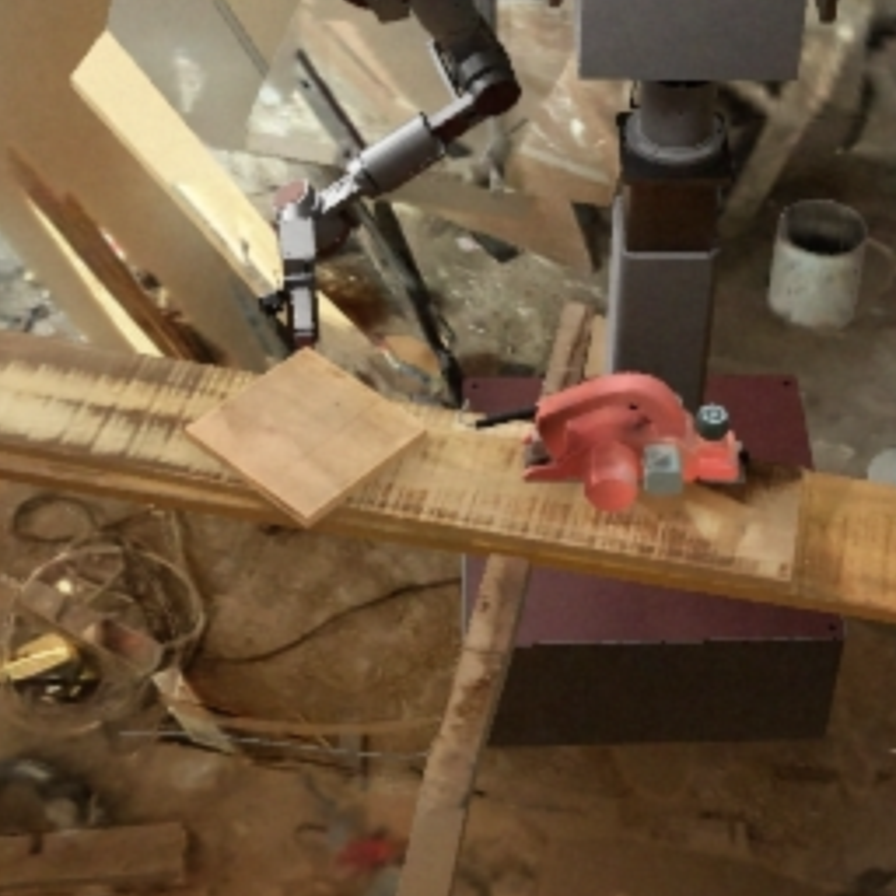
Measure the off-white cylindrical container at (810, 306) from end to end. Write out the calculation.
Real size ≈ 27.1 cm
Edge pixels: (808, 331), (827, 200)
Apparent size = √((827 − 808)² + (331 − 200)²) = 132 px
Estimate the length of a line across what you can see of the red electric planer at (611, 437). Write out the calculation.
Real size ≈ 15.8 cm
Edge pixels: (600, 378), (625, 507)
Apparent size = √((625 − 600)² + (507 − 378)²) = 131 px
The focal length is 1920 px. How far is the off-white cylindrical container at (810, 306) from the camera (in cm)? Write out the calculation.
Distance = focal length × real size ÷ apparent size = 1920 × 27.1 ÷ 132 = 394.2 cm
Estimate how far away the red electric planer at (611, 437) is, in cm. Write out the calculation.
Distance = focal length × real size ÷ apparent size = 1920 × 15.8 ÷ 131 = 231.6 cm
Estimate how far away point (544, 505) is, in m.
2.333
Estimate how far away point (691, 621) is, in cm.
291.6
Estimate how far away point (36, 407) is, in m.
2.406
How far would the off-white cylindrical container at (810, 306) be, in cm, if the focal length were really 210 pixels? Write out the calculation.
Distance = focal length × real size ÷ apparent size = 210 × 27.1 ÷ 132 = 43.1 cm
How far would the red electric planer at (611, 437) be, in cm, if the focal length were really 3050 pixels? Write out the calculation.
Distance = focal length × real size ÷ apparent size = 3050 × 15.8 ÷ 131 = 367.9 cm
